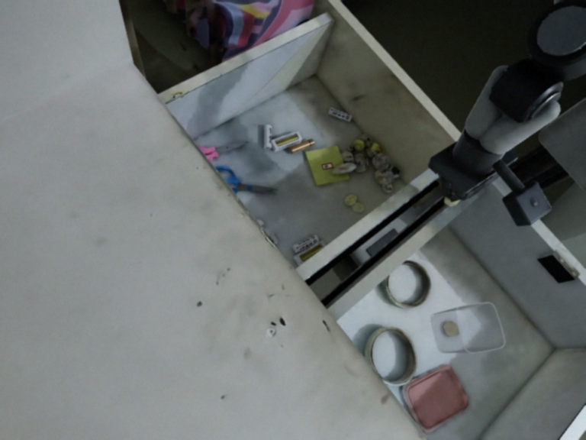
> So how far away from us is the pink box lid near (432,408) in this picture in millimeters?
697 mm
> the depth at the tape roll near (407,377) in millimeters?
690 mm
> Is distance camera to the clear plastic box near (447,327) smaller than 310 mm? Reply YES or NO.
NO
